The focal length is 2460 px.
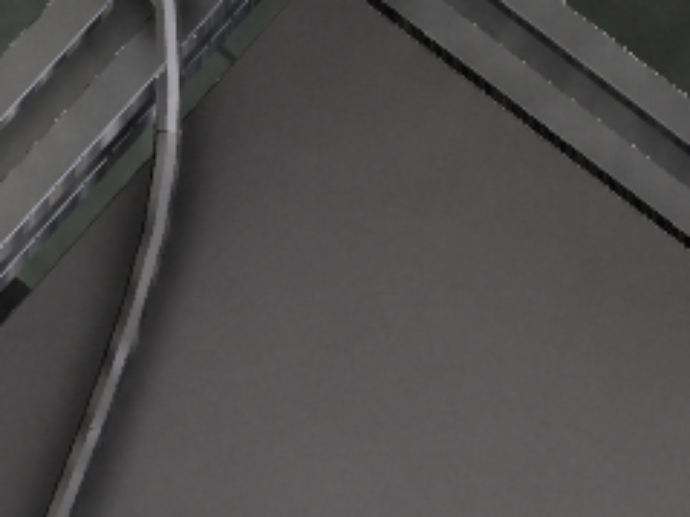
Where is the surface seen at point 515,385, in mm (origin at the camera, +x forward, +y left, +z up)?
(579, -40, -30)

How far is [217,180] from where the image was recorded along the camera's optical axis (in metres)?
0.59

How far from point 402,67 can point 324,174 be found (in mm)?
34

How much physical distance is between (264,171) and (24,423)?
83 mm

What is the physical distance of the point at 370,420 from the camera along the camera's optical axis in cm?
57.3

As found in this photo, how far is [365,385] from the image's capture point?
22.66 inches

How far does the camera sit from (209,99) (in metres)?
0.59

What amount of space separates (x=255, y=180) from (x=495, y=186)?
58 mm

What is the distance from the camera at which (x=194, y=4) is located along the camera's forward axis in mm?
575

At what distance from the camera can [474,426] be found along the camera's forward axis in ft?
1.89

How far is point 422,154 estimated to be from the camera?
1.950ft

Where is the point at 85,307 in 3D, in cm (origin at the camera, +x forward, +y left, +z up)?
(57.5, 6.0, -1.1)

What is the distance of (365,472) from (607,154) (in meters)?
0.10

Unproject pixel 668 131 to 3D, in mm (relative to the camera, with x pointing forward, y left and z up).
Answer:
(610, -80, 32)

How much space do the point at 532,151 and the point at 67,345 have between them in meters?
0.12

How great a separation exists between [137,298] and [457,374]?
0.08 meters

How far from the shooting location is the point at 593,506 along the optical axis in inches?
22.51

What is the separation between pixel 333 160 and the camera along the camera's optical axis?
0.59 m
